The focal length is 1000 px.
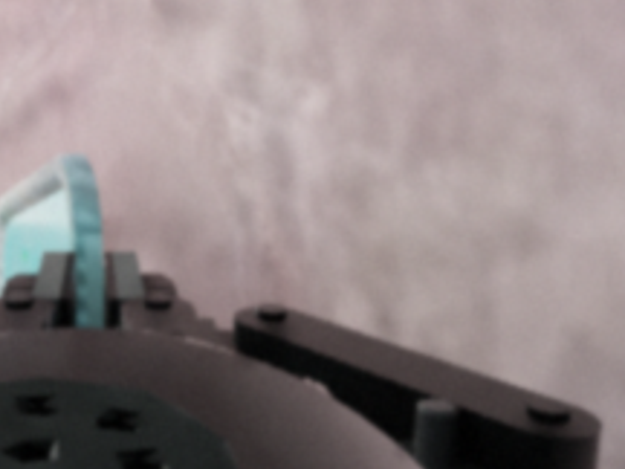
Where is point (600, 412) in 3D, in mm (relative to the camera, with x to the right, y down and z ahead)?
(49, 31, 197)

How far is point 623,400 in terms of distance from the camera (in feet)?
0.63

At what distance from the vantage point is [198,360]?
0.243ft

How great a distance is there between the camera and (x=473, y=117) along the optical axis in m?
0.21

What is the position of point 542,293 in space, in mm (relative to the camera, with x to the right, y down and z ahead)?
(41, 11, 202)

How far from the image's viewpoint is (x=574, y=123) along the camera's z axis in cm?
19.5

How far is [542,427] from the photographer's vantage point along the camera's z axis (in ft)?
0.43

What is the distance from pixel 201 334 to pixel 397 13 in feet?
0.35

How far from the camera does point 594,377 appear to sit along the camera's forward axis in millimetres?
197

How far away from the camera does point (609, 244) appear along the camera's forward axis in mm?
192

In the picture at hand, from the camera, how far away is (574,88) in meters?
0.19

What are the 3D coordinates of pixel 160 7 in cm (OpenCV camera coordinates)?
(-4.2, -6.3, 27.5)

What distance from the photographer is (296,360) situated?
154mm
